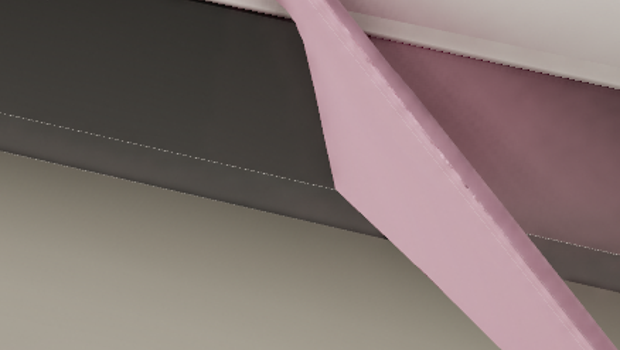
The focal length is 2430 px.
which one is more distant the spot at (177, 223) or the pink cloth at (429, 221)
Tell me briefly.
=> The spot at (177, 223), I'd say.
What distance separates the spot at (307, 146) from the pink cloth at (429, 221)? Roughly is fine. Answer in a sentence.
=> I'd say 3 centimeters.
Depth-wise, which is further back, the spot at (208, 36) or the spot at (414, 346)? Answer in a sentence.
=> The spot at (414, 346) is farther.
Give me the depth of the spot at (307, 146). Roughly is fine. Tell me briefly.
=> Depth: 43 centimeters.
